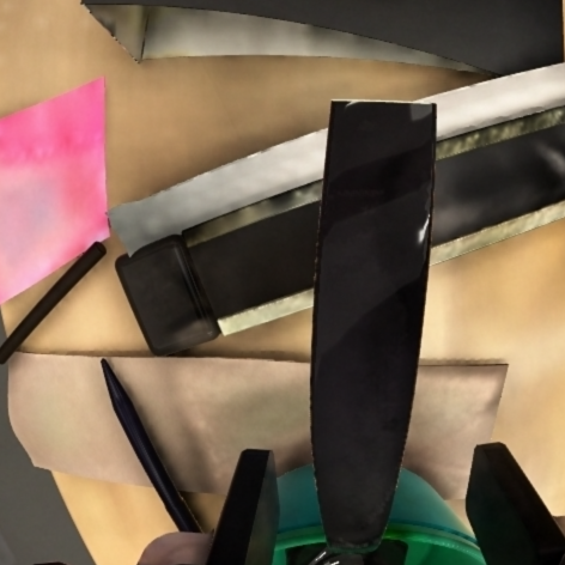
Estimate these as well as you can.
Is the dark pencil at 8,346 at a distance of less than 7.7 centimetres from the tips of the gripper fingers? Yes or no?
No
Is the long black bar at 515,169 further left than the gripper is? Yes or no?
No
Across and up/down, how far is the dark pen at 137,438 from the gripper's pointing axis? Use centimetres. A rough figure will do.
Move the gripper 9 centimetres to the left and 3 centimetres down.
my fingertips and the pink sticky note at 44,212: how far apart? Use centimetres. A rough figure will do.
The pink sticky note at 44,212 is 16 centimetres away.
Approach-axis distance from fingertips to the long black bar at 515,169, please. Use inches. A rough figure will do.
About 2 inches along the axis.
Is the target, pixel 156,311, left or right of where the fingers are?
My answer: left.
